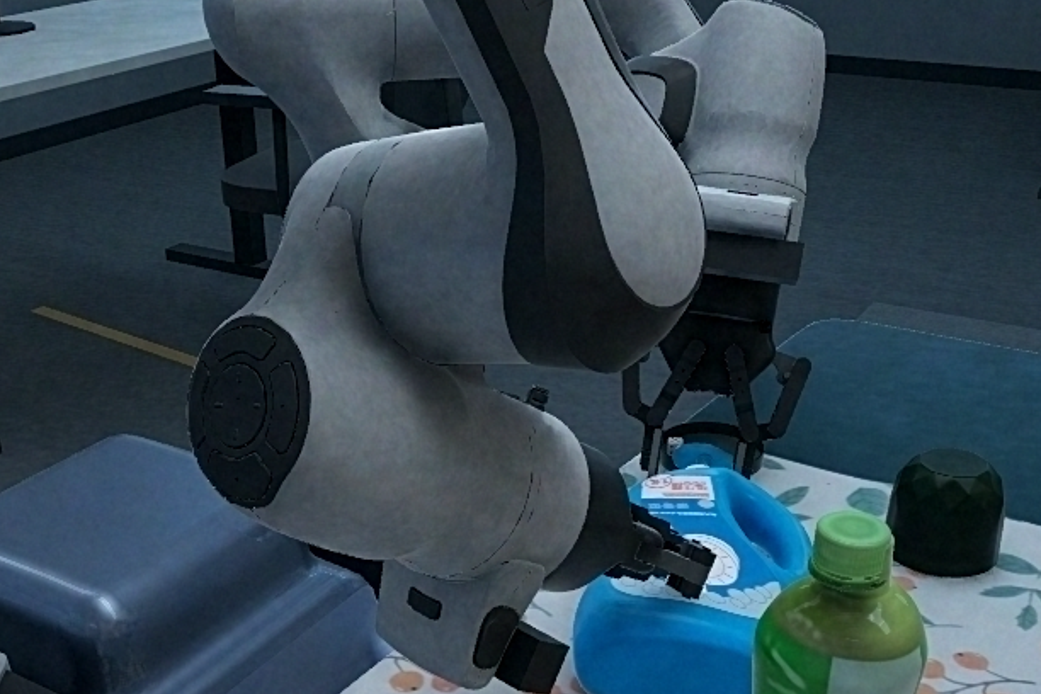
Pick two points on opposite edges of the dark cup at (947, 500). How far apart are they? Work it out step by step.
Physical size ≈ 9.0 cm
Edge pixels: (936, 576), (955, 448)
Size in pixels = √((955 − 936)² + (576 − 448)²) = 129 px
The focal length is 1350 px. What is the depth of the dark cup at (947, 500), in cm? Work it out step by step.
Distance from the camera = focal length × physical size / size in pixels = 1350 × 9.0 / 129 = 94.2 cm
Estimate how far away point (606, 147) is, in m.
0.473
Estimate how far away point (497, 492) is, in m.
0.563
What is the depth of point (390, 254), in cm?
51.9
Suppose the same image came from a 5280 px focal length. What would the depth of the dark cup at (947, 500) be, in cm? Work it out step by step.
Distance from the camera = focal length × physical size / size in pixels = 5280 × 9.0 / 129 = 368.4 cm
